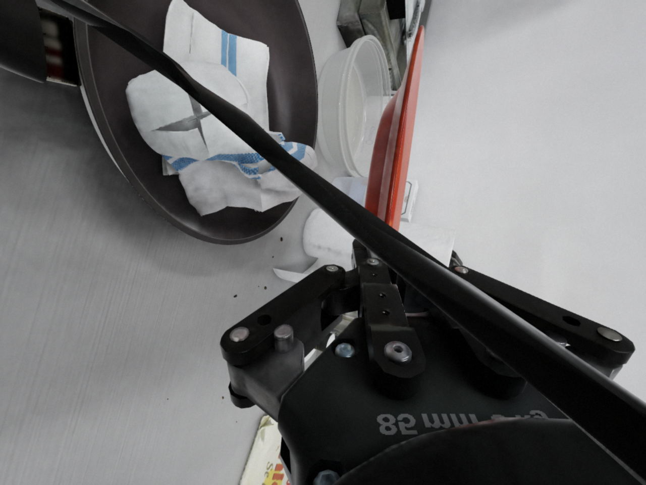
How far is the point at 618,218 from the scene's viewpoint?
1.927 ft

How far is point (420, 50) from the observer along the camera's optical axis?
0.235 metres

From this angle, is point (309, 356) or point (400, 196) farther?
point (309, 356)

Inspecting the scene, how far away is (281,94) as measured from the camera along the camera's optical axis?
1.391ft

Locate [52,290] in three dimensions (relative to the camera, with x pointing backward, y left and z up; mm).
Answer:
(-231, 219, -39)

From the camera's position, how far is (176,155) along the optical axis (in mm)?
234

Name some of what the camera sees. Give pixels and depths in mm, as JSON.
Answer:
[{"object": "red plate", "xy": [394, 169], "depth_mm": 146}]

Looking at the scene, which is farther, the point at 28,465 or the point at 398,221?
the point at 398,221

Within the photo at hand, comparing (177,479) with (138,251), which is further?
(177,479)

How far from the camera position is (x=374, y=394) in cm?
7.0

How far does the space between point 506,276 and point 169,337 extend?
2.224ft

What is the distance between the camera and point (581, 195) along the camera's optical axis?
61.8 centimetres

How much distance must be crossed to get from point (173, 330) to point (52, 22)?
0.965ft

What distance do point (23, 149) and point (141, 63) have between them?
0.119 m

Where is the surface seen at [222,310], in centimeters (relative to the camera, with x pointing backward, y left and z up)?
(-41.4, 14.6, -9.9)

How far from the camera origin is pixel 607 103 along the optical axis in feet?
2.045

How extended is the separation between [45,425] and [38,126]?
245mm

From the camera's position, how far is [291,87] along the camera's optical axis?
1.387ft
